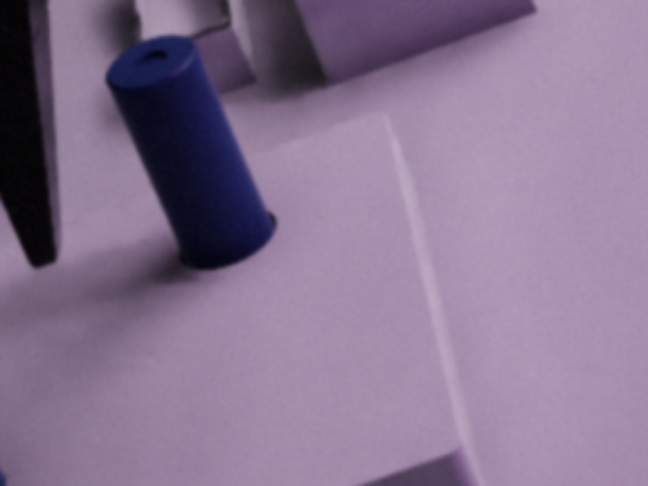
Give me the depth of the blue cylinder at (194, 172).
=> From the viewpoint of this photo, the blue cylinder at (194, 172) is 0.615 metres away.
How far is it from the point at (374, 136) over to the blue cylinder at (194, 172)?
=> The direct distance between the point at (374, 136) and the blue cylinder at (194, 172) works out to 0.040 metres.
How far into the scene is the point at (374, 136), counting from the camera?
=> The point at (374, 136) sits 0.642 metres from the camera.
Say the depth of the point at (424, 424).
=> The point at (424, 424) sits 0.567 metres from the camera.
So how far is the point at (230, 140) from the point at (424, 424)?
=> The direct distance between the point at (230, 140) and the point at (424, 424) works out to 0.073 metres.
need distance the point at (185, 282) to the point at (435, 421)
=> The Euclidean distance from the point at (185, 282) to the point at (435, 421) measures 0.072 metres.
